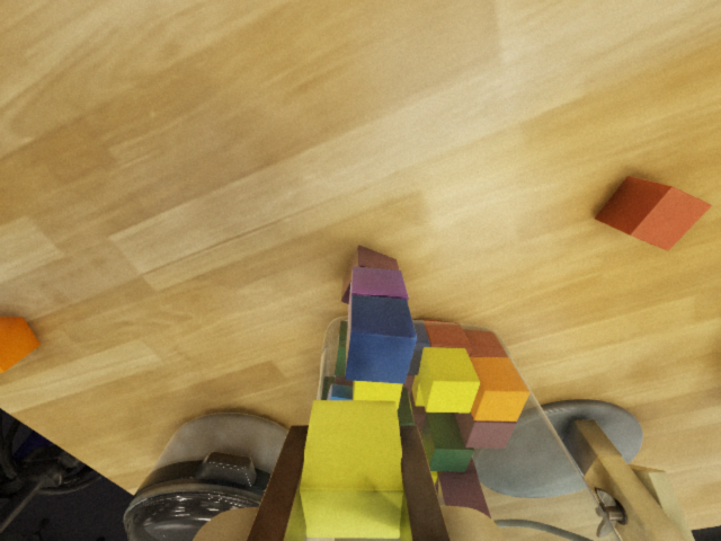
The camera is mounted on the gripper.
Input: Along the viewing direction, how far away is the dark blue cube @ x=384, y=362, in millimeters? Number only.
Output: 113
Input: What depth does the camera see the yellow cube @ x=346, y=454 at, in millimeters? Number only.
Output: 77
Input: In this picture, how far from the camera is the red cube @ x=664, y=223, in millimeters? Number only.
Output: 140
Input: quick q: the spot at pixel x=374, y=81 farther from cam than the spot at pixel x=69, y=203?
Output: no
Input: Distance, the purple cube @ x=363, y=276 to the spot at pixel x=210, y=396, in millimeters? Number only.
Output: 184
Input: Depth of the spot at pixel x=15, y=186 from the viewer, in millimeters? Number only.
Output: 154
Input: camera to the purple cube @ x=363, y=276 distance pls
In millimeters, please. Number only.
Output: 141
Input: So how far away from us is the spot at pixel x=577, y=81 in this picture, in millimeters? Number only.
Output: 134
